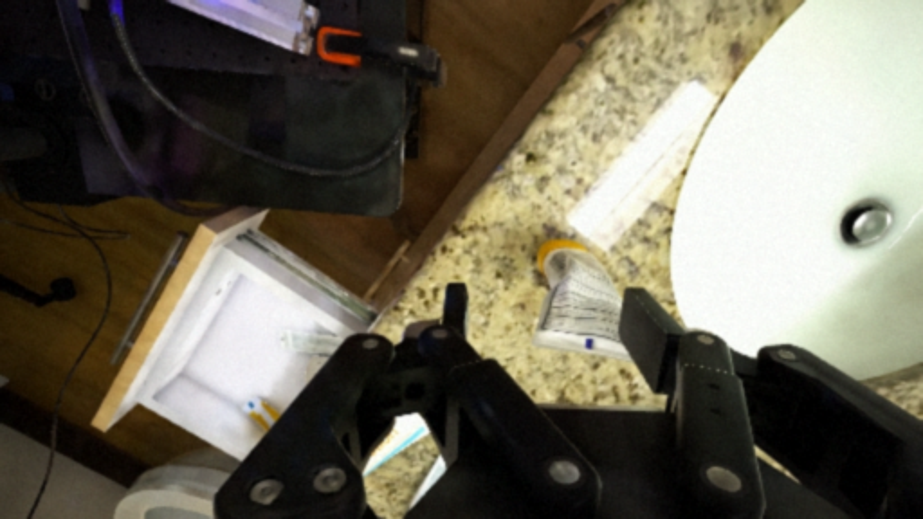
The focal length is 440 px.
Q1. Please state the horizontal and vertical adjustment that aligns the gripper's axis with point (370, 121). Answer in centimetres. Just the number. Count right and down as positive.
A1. [-13.2, -5.4]

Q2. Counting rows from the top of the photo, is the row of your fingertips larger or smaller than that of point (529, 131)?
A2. larger

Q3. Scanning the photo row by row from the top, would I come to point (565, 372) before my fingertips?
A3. no

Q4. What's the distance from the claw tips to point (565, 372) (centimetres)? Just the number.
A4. 25.5

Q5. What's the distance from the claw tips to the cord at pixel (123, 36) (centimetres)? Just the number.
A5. 40.2

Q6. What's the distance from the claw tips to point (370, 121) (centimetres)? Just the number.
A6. 34.0

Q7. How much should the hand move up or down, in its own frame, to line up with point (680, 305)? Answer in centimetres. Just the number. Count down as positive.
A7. 13.3

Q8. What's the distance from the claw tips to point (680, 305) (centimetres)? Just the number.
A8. 36.3

